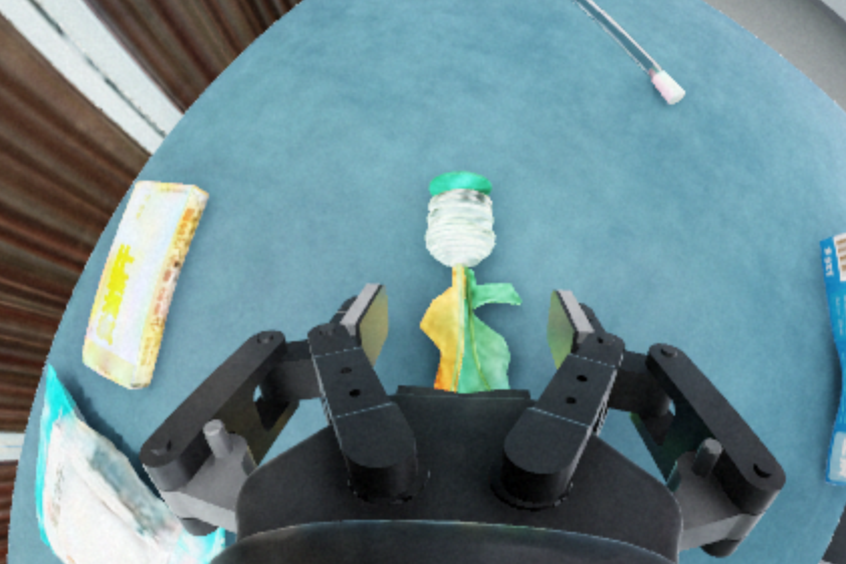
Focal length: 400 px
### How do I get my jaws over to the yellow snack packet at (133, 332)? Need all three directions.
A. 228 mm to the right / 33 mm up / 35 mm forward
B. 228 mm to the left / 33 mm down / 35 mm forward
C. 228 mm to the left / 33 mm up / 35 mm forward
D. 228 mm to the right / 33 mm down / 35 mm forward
B

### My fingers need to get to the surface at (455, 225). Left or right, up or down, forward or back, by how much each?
8 mm to the left / 19 mm up / 62 mm forward

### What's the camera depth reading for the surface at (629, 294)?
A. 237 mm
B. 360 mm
A

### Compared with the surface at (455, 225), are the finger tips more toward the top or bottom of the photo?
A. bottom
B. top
A

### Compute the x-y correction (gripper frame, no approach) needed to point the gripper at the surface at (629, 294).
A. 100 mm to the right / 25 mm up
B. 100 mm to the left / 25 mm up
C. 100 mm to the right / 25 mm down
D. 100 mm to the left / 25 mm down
C

